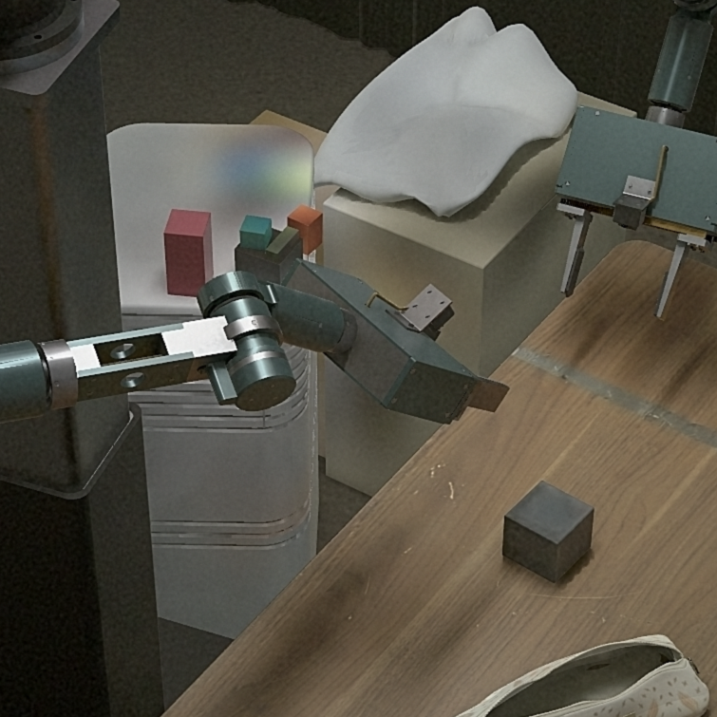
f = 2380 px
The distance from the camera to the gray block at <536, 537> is 6.5 feet.
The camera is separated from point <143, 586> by 7.8 feet.
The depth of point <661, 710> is 6.1 feet.
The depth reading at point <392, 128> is 10.1 feet.
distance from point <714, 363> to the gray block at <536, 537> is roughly 1.1 feet
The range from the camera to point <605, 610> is 6.5 feet.
